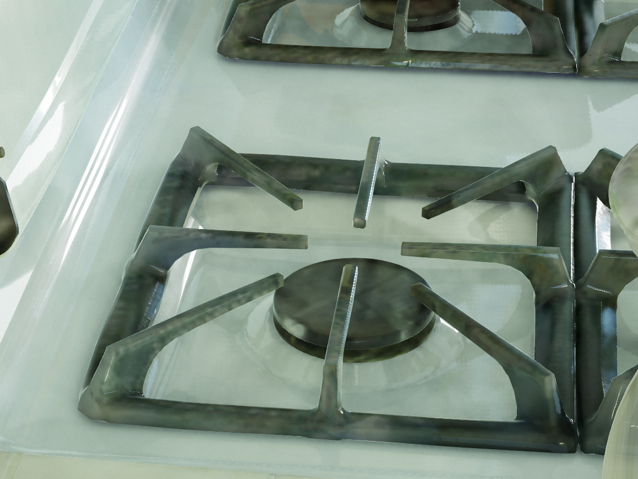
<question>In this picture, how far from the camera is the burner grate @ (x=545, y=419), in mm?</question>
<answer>872</answer>
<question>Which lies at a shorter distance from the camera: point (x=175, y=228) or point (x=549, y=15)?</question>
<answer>point (x=175, y=228)</answer>
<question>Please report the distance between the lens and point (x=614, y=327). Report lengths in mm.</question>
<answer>956</answer>
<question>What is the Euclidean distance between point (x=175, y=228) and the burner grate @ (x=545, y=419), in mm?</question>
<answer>226</answer>
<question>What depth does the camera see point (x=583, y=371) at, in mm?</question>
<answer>911</answer>
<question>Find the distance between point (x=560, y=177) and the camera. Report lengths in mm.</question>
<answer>1077</answer>
